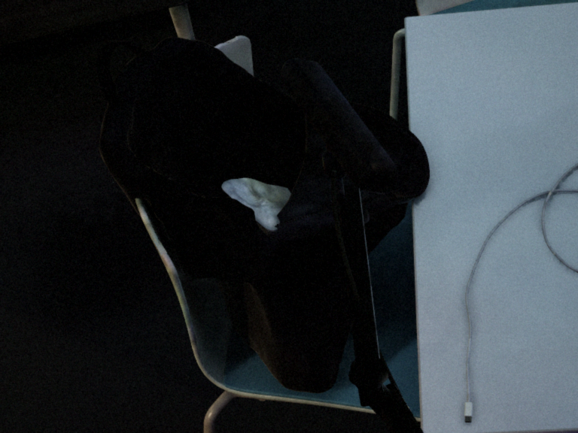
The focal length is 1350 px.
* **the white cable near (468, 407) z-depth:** 1.5 metres
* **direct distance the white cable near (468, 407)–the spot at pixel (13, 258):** 1.5 metres
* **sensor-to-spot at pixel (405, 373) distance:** 1.9 metres
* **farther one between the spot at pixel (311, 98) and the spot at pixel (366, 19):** the spot at pixel (366, 19)
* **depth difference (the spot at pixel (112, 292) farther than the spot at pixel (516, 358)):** 1.1 metres
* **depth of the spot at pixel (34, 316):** 2.7 metres
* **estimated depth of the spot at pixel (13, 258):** 2.8 metres
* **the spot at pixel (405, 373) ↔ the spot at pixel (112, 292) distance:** 1.0 metres
